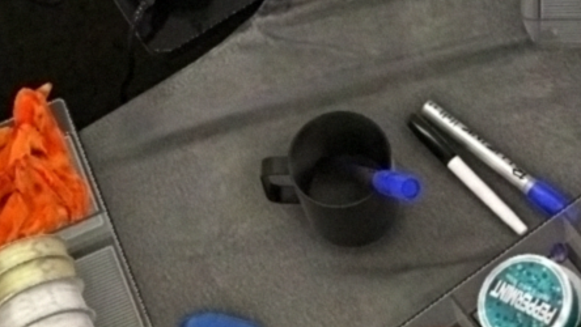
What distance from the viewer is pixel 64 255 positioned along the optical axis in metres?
1.71

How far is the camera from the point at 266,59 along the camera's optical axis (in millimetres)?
1819

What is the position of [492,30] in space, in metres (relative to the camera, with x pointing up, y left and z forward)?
(0.113, -0.172, 1.797)

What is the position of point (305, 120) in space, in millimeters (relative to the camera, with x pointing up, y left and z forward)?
(36, -13, 1792)

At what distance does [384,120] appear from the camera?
5.853 feet

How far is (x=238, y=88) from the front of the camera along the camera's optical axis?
181.2cm

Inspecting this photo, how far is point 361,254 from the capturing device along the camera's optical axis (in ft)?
5.71

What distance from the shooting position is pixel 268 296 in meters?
1.74

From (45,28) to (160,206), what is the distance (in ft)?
3.12

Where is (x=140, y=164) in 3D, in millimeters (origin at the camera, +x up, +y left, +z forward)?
(-1, 128, 1801)

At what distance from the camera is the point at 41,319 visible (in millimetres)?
1672

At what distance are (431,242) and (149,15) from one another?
0.33 meters

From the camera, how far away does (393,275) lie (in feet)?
5.67

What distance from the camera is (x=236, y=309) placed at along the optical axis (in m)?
1.74
